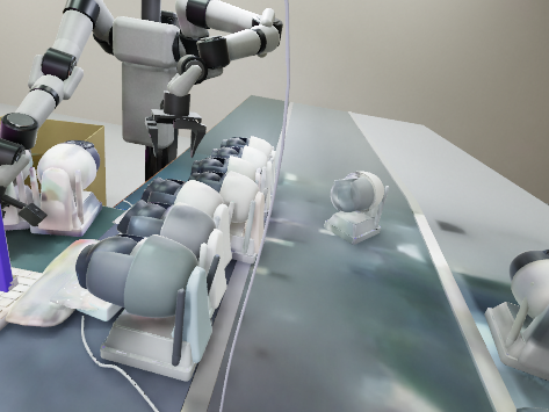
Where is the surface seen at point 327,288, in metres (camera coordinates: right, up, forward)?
(0.116, -0.180, 0.760)

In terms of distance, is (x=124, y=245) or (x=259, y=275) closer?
(x=124, y=245)

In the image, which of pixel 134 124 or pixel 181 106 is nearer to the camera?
pixel 181 106

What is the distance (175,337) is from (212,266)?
0.370 feet

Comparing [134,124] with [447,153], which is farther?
[447,153]

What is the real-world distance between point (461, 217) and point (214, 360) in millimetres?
1068

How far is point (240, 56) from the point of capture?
76.6cm

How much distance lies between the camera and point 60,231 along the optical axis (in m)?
0.751

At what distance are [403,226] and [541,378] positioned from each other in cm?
52.9

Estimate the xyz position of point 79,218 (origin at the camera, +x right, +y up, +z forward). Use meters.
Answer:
(-0.449, -0.028, 0.763)

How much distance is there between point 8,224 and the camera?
0.727m

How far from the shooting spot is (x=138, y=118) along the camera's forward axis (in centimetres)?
114.0

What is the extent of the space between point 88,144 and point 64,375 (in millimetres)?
547

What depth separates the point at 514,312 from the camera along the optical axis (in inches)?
27.99

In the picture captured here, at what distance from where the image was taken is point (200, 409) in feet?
1.567

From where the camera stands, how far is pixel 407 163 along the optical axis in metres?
1.819

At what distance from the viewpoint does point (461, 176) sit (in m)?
1.744
